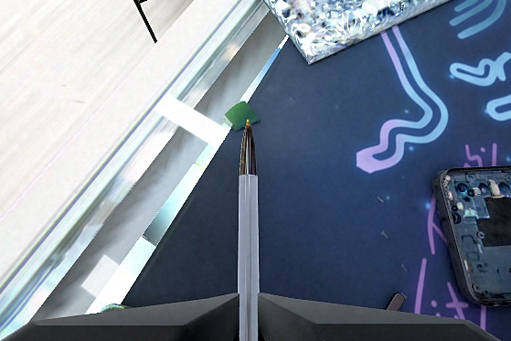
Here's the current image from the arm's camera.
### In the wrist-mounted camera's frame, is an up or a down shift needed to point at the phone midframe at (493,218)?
up

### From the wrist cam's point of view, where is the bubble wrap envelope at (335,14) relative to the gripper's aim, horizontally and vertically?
64 mm to the right, 170 mm up

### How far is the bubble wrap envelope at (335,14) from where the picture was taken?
approximately 179 mm

